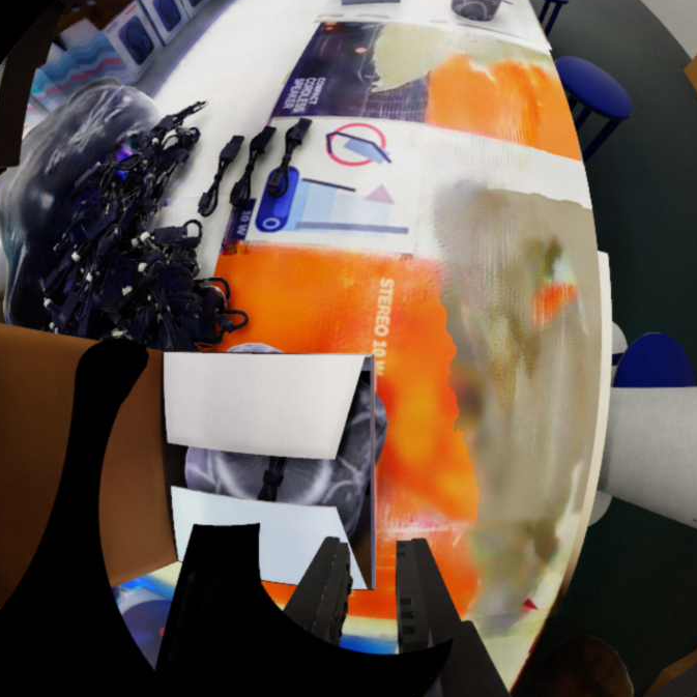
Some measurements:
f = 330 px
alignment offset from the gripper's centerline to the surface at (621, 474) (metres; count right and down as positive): +0.29, +0.08
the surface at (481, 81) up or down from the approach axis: up
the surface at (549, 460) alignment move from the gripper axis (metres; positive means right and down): +0.13, +0.02
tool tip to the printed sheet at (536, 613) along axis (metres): 0.16
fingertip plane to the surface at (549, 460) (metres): 0.16
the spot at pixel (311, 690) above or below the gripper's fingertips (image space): below
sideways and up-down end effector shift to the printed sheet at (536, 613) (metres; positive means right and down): +0.14, +0.18
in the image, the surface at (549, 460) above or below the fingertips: above
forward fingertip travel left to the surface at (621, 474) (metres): 0.24
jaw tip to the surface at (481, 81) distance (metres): 0.42
